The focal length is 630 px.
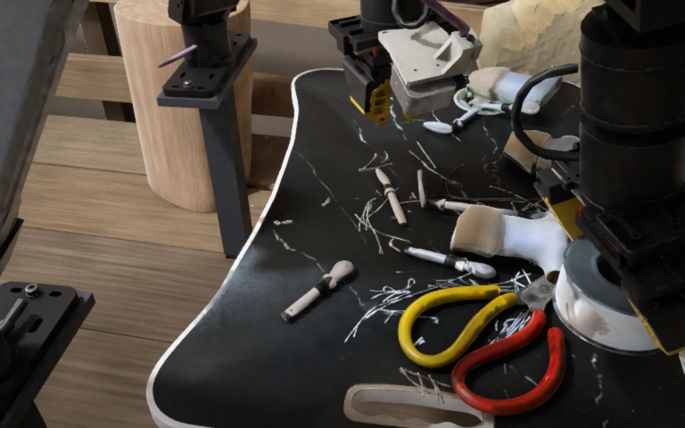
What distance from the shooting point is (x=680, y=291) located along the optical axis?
0.348 meters

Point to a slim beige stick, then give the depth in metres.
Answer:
[383, 177], 0.669 metres

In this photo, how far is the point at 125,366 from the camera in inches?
36.10

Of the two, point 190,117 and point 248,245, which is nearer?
point 248,245

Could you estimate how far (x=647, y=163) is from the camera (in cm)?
32.9

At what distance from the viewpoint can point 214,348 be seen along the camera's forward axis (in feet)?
1.638

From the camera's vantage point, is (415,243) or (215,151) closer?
(415,243)

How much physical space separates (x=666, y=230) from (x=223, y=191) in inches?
29.97

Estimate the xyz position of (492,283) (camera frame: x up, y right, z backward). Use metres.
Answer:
(-0.061, 0.131, -0.551)

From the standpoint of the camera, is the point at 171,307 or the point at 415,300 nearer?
the point at 415,300

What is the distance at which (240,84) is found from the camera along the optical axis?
1123 mm

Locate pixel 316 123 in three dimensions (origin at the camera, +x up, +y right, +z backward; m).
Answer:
(0.112, -0.033, -0.781)

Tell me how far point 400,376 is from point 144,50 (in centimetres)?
78.3

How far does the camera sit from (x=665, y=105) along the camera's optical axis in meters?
0.307

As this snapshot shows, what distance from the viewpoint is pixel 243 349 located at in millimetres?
497

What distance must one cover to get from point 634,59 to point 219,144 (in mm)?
736

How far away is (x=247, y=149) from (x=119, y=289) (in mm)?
363

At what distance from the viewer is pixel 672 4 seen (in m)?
0.265
